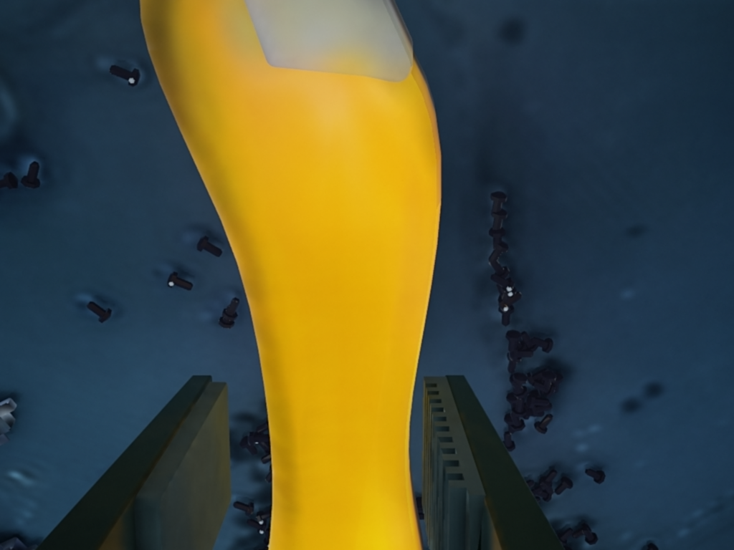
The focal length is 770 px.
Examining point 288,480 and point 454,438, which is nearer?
point 454,438

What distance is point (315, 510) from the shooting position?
0.131 metres

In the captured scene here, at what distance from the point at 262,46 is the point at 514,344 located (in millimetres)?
122

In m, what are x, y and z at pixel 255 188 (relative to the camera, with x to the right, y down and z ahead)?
(-0.015, -0.011, 0.101)

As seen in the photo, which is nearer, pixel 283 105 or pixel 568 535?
pixel 283 105

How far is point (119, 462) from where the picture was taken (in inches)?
3.92

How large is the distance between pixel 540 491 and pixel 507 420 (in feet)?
0.099

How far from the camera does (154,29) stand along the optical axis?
92 millimetres

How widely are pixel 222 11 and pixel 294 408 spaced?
60 mm

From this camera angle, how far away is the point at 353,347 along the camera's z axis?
0.374 ft

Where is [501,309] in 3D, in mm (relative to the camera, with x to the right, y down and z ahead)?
(33, 8, 188)

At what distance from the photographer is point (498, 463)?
99mm

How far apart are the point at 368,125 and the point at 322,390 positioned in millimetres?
43

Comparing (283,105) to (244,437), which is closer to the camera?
(283,105)

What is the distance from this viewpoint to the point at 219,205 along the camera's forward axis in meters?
0.104

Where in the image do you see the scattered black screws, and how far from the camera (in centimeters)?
(540, 405), 20.6 centimeters

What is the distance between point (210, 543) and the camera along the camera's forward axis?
121 millimetres

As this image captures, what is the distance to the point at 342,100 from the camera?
0.095 metres
